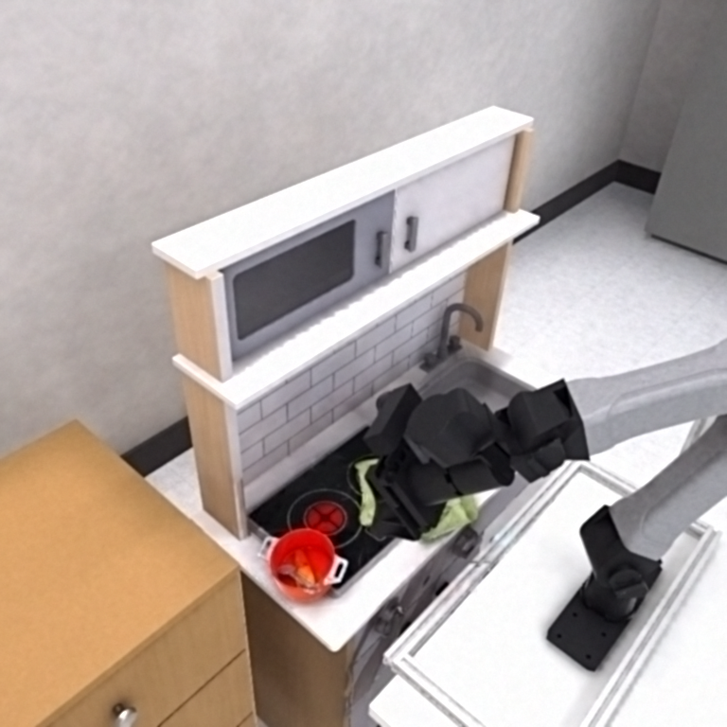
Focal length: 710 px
[request] Which is at a greater distance from the camera, the spot at column 52, row 283 or the stove knob at column 394, row 624? Reply in plain English.
[reply] I think the spot at column 52, row 283.
[request] What's the distance to the tap spout at column 463, row 307 from the camera position? Reply in plain English.
[reply] About 1.23 metres.
[request] What's the distance to the spot at column 583, row 454 from the camera position? Reply in plain English.
[reply] 0.70 metres from the camera.
[request] Can you tell if the spot at column 718, row 588 is closer to the camera than the spot at column 220, row 124?
[reply] yes
[request] The stove knob at column 394, row 624 to the tap spout at column 463, row 307, how far? Reply in plain English.
[reply] Roughly 0.55 metres.
[request] Can you measure the spot at column 79, row 292 to the spot at column 718, row 588? Reply in plain English.
[reply] Roughly 1.21 metres in a straight line.
[request] Which is the more faraway one, the spot at column 79, row 292 or the spot at column 373, row 53? Reply in plain English.
[reply] The spot at column 373, row 53, by depth.
[request] If you stretched a string from the spot at column 373, row 53 straight to the spot at column 151, row 160, how long would it be? Reply in plain English.
[reply] That's roughly 0.65 metres.
